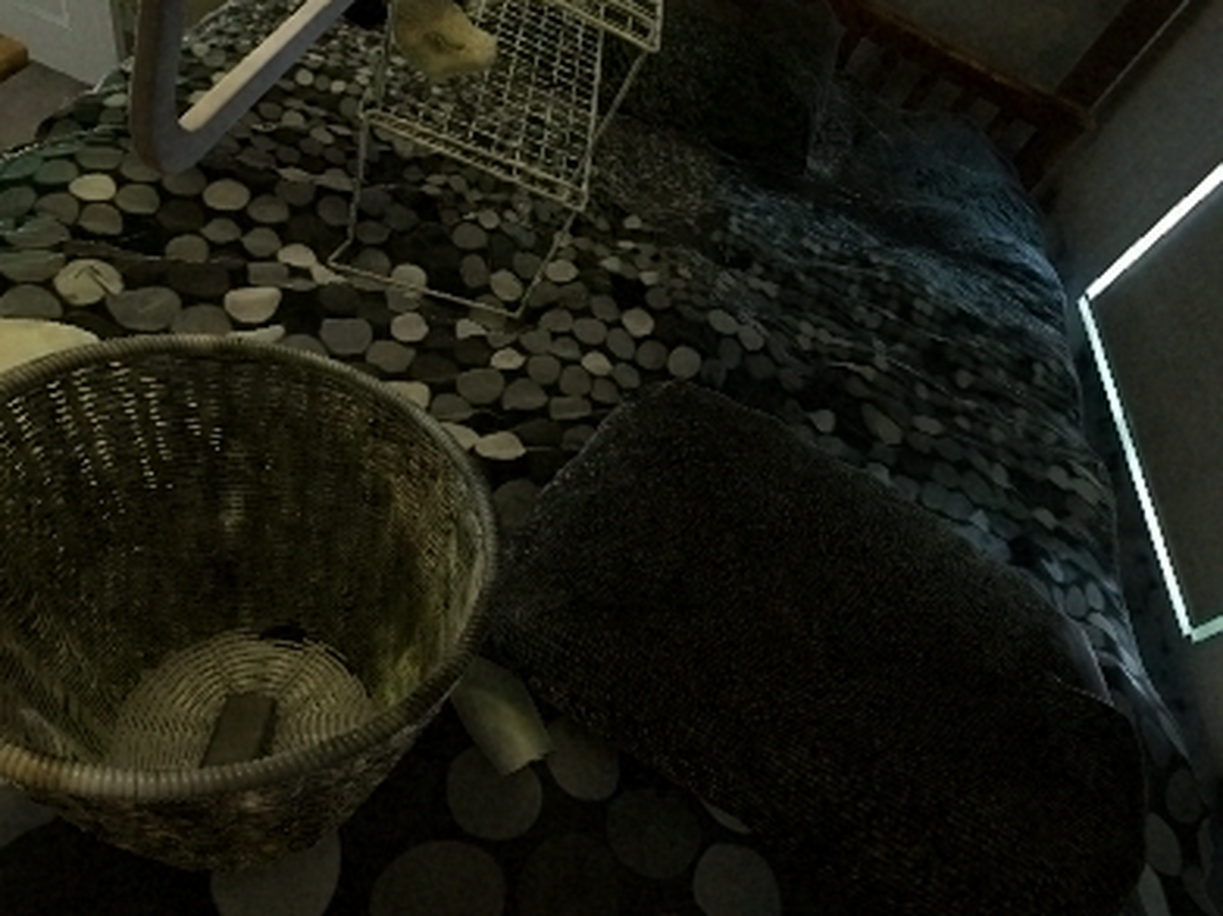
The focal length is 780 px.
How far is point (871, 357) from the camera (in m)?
1.15
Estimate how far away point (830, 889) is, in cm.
64.2
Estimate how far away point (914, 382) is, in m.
1.17
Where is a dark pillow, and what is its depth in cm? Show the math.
Location: (642, 548)
Edge pixels: (551, 481), (1141, 876)
Size in pixels = √((1141 - 551)² + (876 - 481)²) = 710 px
Physical size ≈ 59.0 cm
Distance = focal length × physical size / size in pixels = 780 × 59.0 / 710 = 64.8 cm
